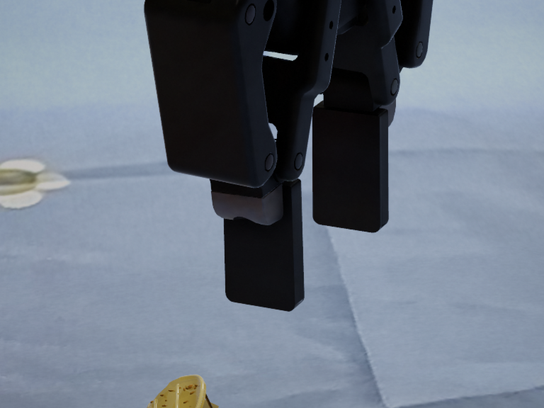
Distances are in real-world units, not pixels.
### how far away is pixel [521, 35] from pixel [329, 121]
I get 40.3 centimeters.

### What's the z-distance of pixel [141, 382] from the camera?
I'd say 87.5 centimeters.

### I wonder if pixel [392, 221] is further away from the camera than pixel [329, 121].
Yes

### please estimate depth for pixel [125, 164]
Depth: 104.0 centimeters.

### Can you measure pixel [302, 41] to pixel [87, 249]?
That's roughly 27.1 centimeters.

